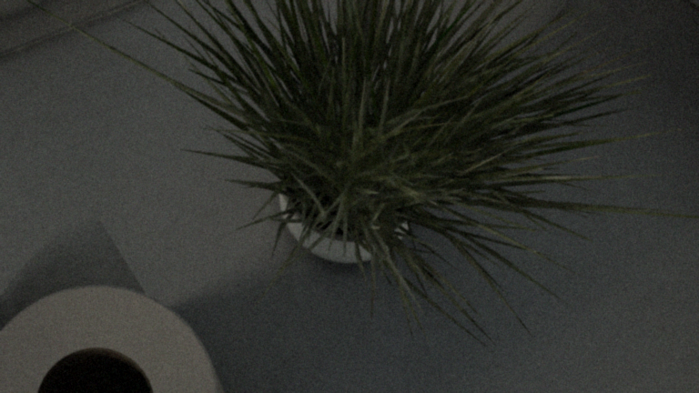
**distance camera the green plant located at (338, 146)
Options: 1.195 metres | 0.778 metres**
0.778 metres

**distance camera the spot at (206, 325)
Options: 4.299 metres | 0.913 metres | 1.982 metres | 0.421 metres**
0.913 metres

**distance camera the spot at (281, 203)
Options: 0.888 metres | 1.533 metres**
0.888 metres

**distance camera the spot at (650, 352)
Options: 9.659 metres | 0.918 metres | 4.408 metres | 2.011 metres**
0.918 metres

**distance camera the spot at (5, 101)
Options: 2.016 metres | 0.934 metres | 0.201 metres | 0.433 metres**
0.934 metres

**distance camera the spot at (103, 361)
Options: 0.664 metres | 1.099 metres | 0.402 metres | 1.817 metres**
0.664 metres

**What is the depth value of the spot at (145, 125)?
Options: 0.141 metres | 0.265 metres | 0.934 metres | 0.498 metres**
0.934 metres

